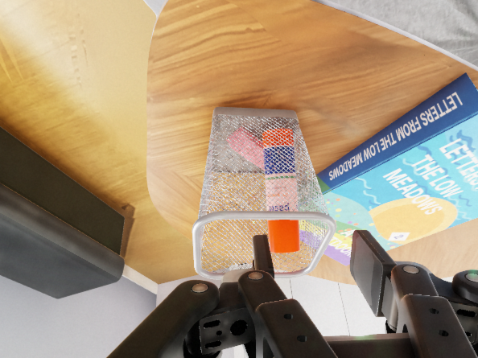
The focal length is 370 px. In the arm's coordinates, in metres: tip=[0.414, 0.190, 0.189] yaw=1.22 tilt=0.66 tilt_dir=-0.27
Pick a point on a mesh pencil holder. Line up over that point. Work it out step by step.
Mesh pencil holder: at (264, 121)
Going straight down, the gripper lands at: (270, 34)
Offset right in the image: about -0.005 m
Offset up in the image: about -0.066 m
Image right, in the arm's axes = (cos(yaw), sin(yaw)) = (cos(1.22), sin(1.22)) = (0.344, 0.939)
Image up, in the arm's axes = (-sin(yaw), cos(yaw)) = (-0.939, 0.344)
Move = offset right * image right + offset up * image up = -0.005 * (0.344, 0.939) + (-0.066) * (-0.939, 0.344) = (0.060, -0.027) m
New position = tip + move = (0.414, 0.190) + (0.060, -0.027) = (0.474, 0.163) m
Length of the move = sqrt(0.060^2 + (-0.027)^2) = 0.066 m
Already lined up (within 0.02 m)? 0.066 >= 0.02, so no
